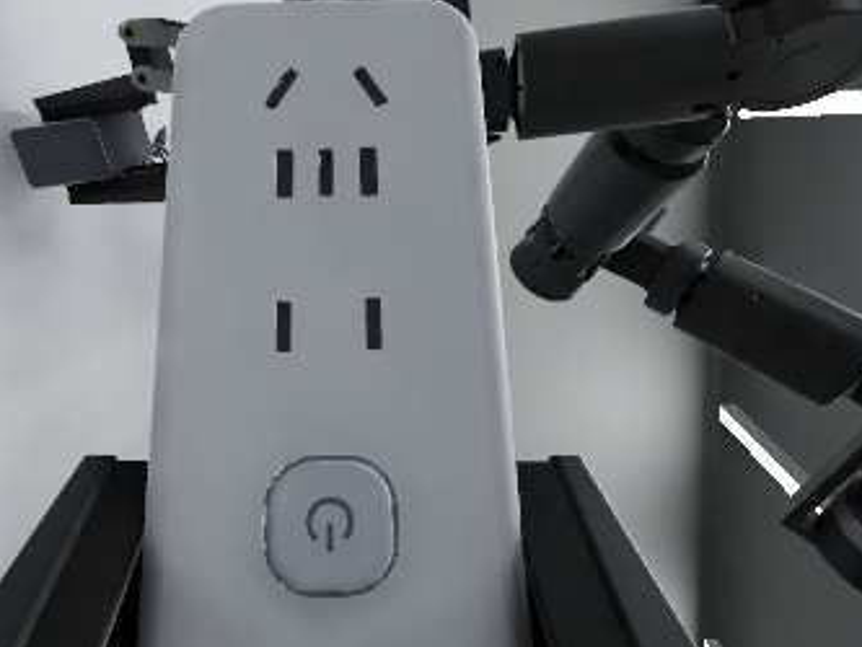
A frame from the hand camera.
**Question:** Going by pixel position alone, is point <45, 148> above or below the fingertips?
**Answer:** above

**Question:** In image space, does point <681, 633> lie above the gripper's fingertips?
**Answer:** no

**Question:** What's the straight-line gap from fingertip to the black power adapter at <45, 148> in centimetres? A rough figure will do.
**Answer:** roughly 28 cm

